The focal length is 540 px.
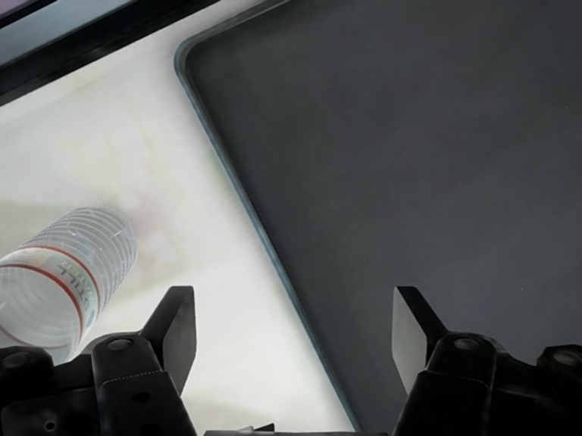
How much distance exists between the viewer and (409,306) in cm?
13.8

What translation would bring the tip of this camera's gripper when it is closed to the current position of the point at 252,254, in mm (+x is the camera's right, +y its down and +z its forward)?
(-29, -1, 238)

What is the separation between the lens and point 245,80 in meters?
0.364

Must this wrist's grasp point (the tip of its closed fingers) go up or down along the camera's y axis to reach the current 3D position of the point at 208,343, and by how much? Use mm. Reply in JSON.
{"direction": "down", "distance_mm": 69}

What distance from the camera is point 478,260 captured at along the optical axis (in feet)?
1.330

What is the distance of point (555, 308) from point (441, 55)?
215 mm

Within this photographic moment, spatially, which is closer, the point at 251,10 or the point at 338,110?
the point at 251,10

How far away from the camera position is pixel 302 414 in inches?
17.22

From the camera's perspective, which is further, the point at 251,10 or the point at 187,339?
the point at 251,10

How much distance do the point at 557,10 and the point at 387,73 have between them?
120mm

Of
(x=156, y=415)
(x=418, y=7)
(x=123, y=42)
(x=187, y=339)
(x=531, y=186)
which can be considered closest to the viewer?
(x=156, y=415)

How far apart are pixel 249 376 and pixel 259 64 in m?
0.238

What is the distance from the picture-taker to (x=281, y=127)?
37.3 centimetres

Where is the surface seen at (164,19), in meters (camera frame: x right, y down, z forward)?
(-0.147, -0.231, 0.625)

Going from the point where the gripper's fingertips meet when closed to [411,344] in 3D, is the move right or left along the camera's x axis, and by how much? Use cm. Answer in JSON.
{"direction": "right", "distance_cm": 2.9}

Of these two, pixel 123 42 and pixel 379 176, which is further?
pixel 123 42

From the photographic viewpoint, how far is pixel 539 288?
414 millimetres

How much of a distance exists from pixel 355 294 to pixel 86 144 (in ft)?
0.730

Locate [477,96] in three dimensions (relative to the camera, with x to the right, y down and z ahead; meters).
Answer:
(0.129, -0.084, 0.374)

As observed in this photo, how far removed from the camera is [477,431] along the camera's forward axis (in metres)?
0.076

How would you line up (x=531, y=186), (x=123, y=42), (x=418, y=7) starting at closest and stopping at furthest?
(x=418, y=7) < (x=531, y=186) < (x=123, y=42)

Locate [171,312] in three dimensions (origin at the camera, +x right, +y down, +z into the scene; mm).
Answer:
(-30, 23, 134)

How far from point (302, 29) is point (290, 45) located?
0.013 metres

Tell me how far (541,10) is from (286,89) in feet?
0.585

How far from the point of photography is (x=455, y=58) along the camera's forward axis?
36.6 cm

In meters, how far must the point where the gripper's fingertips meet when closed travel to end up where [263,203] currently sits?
0.229

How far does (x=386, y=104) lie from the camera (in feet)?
1.222
